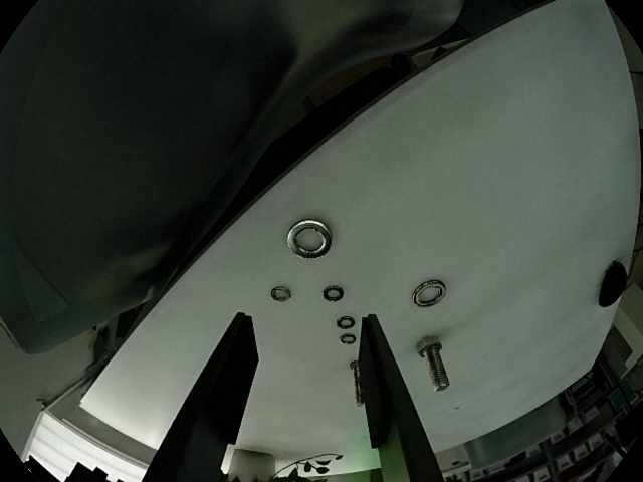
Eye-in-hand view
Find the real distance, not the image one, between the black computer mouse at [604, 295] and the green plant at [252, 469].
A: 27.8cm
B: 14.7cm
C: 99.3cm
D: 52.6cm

C

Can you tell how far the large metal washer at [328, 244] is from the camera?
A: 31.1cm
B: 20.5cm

B

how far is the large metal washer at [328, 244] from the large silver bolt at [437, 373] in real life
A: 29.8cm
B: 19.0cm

B

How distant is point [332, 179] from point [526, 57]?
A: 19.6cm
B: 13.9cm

A

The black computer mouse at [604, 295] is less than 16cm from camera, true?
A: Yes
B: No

B

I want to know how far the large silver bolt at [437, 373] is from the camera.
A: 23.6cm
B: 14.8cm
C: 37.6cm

A

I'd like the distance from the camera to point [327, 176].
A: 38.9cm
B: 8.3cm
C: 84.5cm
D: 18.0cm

D

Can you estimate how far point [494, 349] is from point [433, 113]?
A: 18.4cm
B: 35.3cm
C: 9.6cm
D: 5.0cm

B

